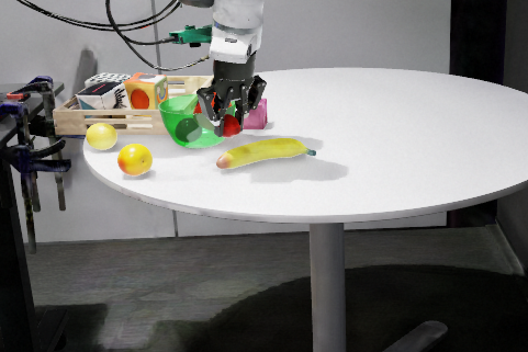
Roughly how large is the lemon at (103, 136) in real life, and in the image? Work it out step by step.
True size ≈ 6.0 cm
Opposite edges: (85, 136), (117, 136)
Size in the image = 117 − 85 = 32 px
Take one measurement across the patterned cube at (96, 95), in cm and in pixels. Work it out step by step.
True size ≈ 10.9 cm
Opposite edges: (75, 95), (128, 95)
Size in the image = 128 − 75 = 53 px
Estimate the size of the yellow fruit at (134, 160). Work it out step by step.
True size ≈ 6.1 cm
Opposite edges: (117, 160), (152, 160)
Size in the image = 152 − 117 = 35 px
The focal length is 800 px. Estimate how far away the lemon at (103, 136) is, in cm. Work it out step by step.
Depth = focal length × true size / size in the image = 800 × 6.0 / 32 = 150.0 cm
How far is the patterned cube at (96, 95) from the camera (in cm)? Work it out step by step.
Depth = focal length × true size / size in the image = 800 × 10.9 / 53 = 164.5 cm
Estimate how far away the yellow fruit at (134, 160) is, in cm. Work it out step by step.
Depth = focal length × true size / size in the image = 800 × 6.1 / 35 = 139.4 cm
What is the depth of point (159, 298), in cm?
251.1
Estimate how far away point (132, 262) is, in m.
2.757
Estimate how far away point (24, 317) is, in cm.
190.3
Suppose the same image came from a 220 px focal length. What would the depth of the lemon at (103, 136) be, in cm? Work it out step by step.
Depth = focal length × true size / size in the image = 220 × 6.0 / 32 = 41.2 cm
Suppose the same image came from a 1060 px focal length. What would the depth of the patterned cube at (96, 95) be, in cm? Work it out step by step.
Depth = focal length × true size / size in the image = 1060 × 10.9 / 53 = 218.0 cm
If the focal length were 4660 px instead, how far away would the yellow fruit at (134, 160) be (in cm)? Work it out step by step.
Depth = focal length × true size / size in the image = 4660 × 6.1 / 35 = 812.2 cm
